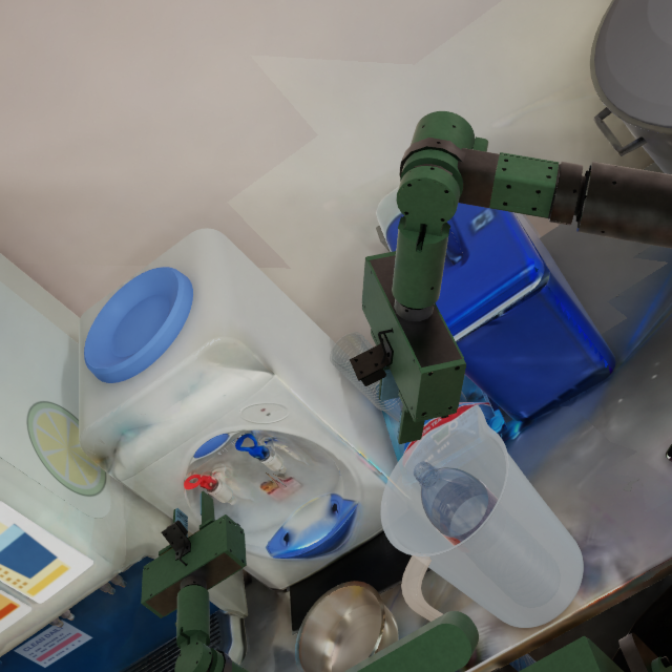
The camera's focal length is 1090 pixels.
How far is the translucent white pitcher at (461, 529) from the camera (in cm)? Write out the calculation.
Actual span ≈ 30.6 cm
Edges: (405, 452), (531, 627)
Span in pixels = √((531 - 405)² + (627 - 452)²) = 216 px
Distance = focal length × actual span / span in pixels = 1090 × 30.6 / 216 = 154.4 cm
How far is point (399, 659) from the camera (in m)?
0.986
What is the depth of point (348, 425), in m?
1.760
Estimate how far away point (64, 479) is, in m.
1.604
